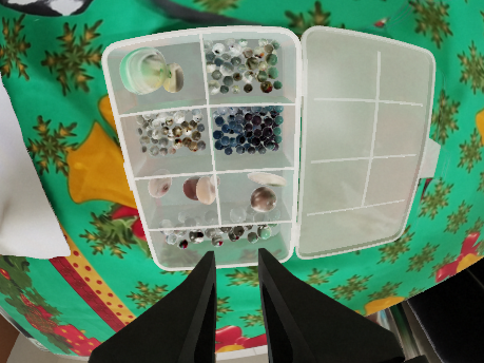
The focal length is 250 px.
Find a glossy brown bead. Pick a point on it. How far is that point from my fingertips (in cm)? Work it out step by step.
Where the fingertips would meet: pixel (236, 259), depth ~ 11.5 cm
Glossy brown bead: pixel (263, 202), depth ~ 14.9 cm
Forward = object depth - fingertip depth = 14.9 - 11.5 = 3.4 cm
Right of the fingertips ~ 1.7 cm
Down from the fingertips ~ -2.5 cm
Distance = sqrt(forward**2 + right**2 + down**2) = sqrt(3.4**2 + 1.7**2 + (-2.5)**2) = 4.5 cm
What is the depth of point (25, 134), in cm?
13.2
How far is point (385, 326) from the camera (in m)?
0.34
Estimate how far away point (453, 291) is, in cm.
37.1
